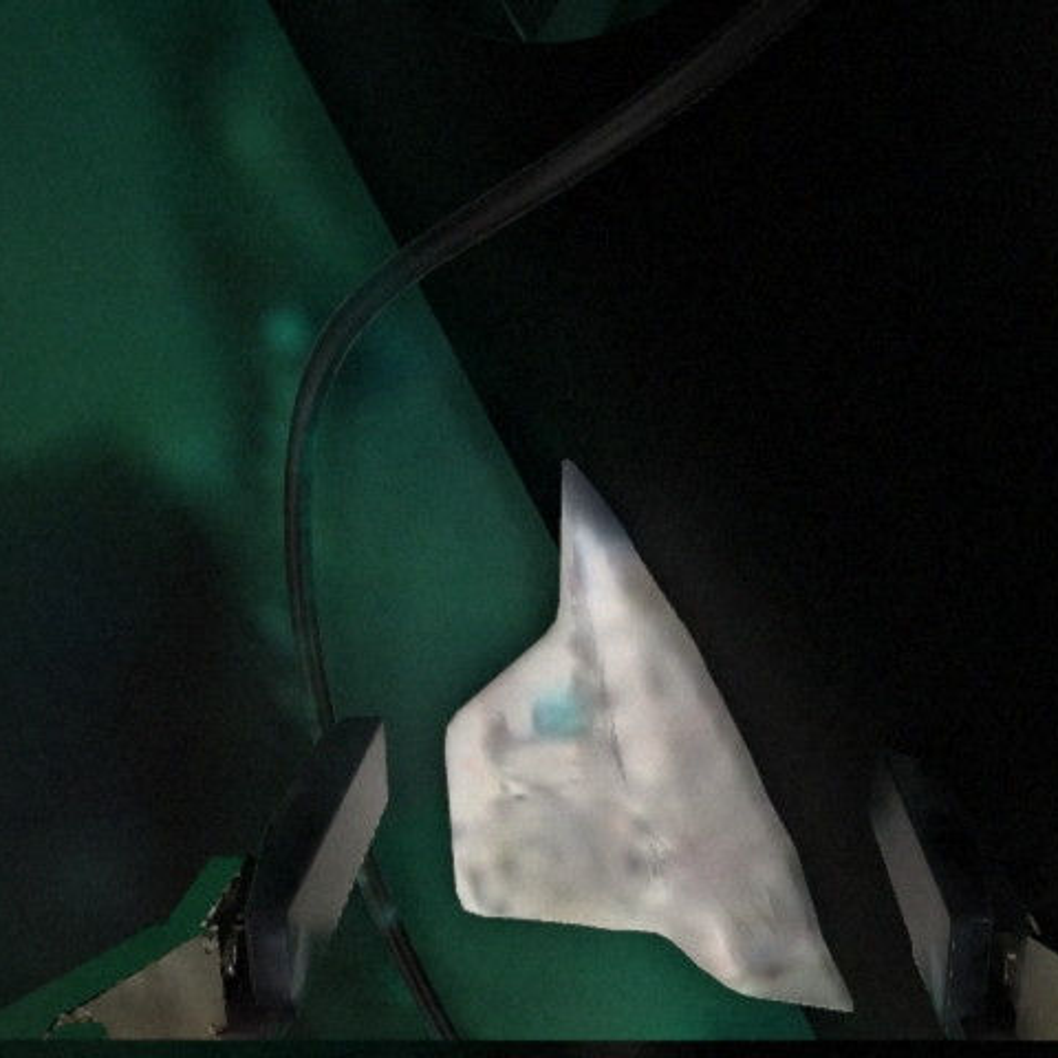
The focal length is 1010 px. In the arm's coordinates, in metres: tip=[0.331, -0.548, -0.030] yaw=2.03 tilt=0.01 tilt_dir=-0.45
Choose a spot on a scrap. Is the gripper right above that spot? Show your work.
Scrap: pixel (653, 796)
Going straight down, the gripper lands at: (630, 727)
Offset right in the picture ~ 0.004 m
Offset up in the picture ~ -0.015 m
Picture right, in the arm's axes = (cos(yaw), sin(yaw)) = (cos(2.03), sin(2.03)) = (-0.443, 0.896)
Picture up, in the arm's axes = (-sin(yaw), cos(yaw)) = (-0.896, -0.443)
Move = offset right * picture right + offset up * picture up = 0.004 * (-0.443, 0.896) + (-0.015) * (-0.896, -0.443) = (0.012, 0.010) m
Target = tip + move = (0.331, -0.548) + (0.012, 0.010) = (0.343, -0.538) m
Distance to move = sqrt(0.012**2 + 0.010**2) = 0.016 m
Lined up (within 0.02 m)? 0.016 < 0.02, so yes
